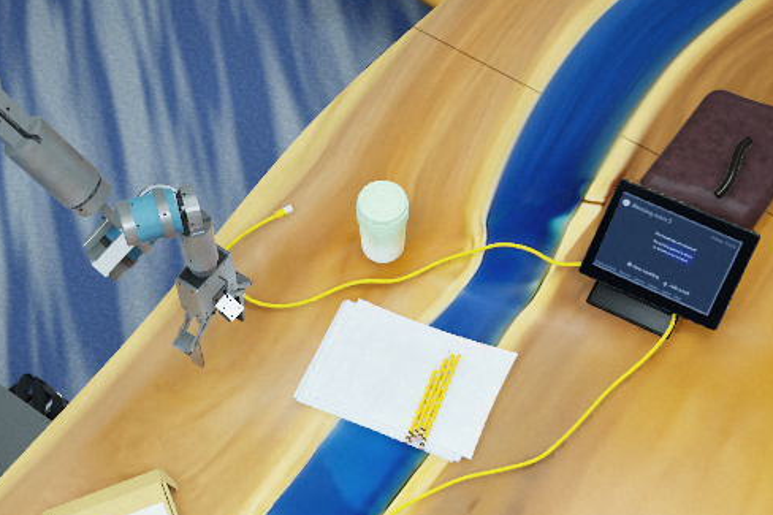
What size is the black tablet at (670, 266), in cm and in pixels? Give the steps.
Physical span ≈ 25.1 cm
Edges: (595, 233), (733, 295)
Apparent span = √((733 − 595)² + (295 − 233)²) = 151 px
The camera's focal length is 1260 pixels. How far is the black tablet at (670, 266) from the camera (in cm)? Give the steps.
Distance = focal length × physical span ÷ apparent span = 1260 × 25.1 ÷ 151 = 209.4 cm
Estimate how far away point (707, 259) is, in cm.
208.9
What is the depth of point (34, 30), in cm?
347.8
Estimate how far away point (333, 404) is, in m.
2.13
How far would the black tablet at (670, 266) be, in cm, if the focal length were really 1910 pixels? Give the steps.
Distance = focal length × physical span ÷ apparent span = 1910 × 25.1 ÷ 151 = 317.5 cm
